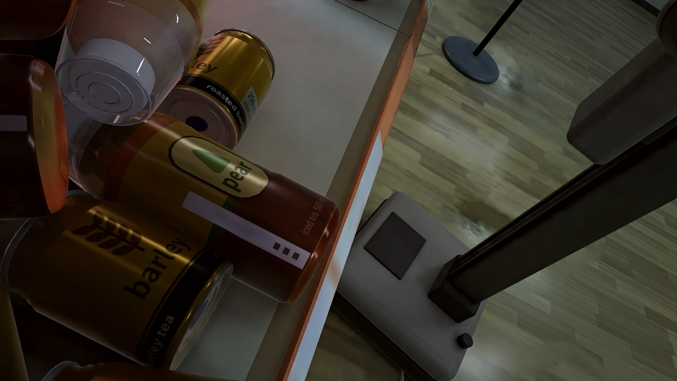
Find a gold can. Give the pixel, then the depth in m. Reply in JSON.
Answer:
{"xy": [118, 257], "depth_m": 0.195}

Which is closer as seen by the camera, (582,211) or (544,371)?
(582,211)

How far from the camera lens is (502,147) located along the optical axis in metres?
2.246

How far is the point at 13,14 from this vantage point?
0.182 metres

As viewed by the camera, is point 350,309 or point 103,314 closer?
point 103,314

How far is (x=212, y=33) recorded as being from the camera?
1.377 feet

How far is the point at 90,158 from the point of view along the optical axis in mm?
231

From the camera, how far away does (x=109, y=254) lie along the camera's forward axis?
19.4 cm

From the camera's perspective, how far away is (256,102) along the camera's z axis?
0.320m

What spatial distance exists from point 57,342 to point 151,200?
91mm

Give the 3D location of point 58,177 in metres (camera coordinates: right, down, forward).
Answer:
(-0.120, -0.006, 0.175)

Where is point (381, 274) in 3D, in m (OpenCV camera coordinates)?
(0.131, 0.252, 1.234)

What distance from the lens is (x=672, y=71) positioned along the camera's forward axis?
24.99 inches

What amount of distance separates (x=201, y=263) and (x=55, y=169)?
0.251 ft

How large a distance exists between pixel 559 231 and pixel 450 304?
1.355ft

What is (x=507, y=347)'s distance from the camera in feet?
4.950

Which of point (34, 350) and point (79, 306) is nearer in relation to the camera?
point (79, 306)

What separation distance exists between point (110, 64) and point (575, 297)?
2.051 meters
